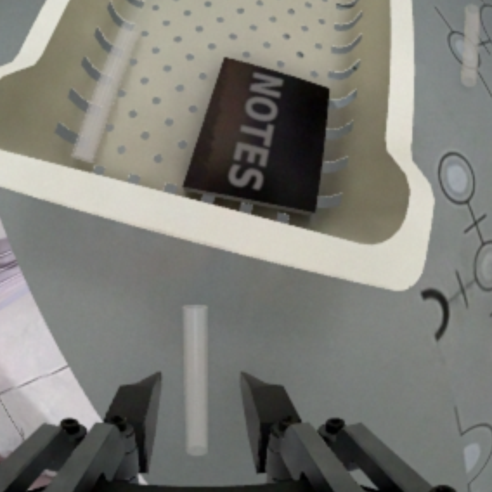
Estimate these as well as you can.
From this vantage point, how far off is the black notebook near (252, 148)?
~17.5 centimeters.
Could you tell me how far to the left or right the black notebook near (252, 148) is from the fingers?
Right 2.6 centimeters.
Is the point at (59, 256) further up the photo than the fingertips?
Yes.
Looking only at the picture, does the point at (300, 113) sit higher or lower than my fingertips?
Higher.
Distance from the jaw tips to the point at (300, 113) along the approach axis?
~1.9 centimeters.
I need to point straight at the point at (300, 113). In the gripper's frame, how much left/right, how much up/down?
Right 5.4 centimeters and up 13.3 centimeters.
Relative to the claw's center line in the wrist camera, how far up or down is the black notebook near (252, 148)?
Up 11.3 centimeters.
